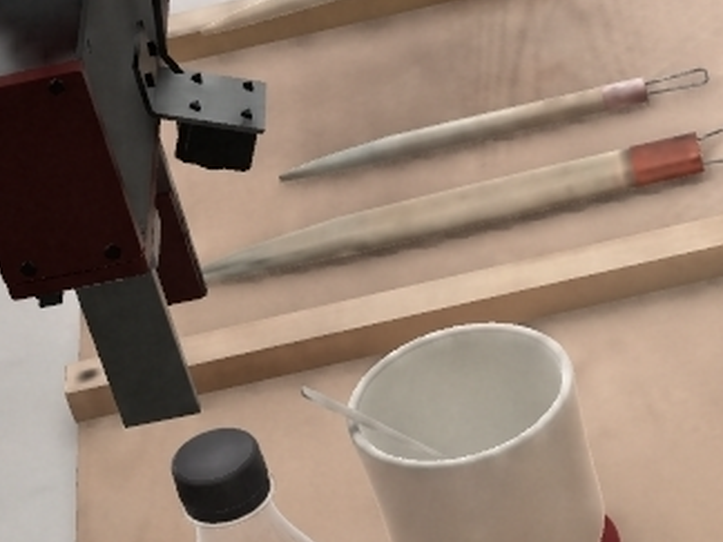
Prompt: Can you tell if the white ceramic mug near (445, 520) is more than 4 metres away from the camera?
[1] No
[2] Yes
Response: 1

Prompt: Please tell me the depth of the spot at (677, 68) as seen from the camera.
[1] 5.44 metres
[2] 2.03 metres
[3] 3.33 metres
Response: 2

Prompt: Tell me the distance from the viewpoint to the spot at (400, 353).
[1] 3.15 metres
[2] 1.75 metres
[3] 5.67 metres
[4] 0.97 metres
Response: 2

Prompt: Say how much deeper the spot at (610, 389) sits than the spot at (32, 5).
[1] 0.53 metres
[2] 0.34 metres
Response: 1

Prompt: I wonder if the spot at (340, 230) is further away from the camera than the spot at (436, 531).
[1] No
[2] Yes
Response: 2

Prompt: Give me the range from the camera to the spot at (592, 121).
[1] 12.96 metres
[2] 3.75 metres
[3] 6.97 metres
[4] 2.02 metres
Response: 4

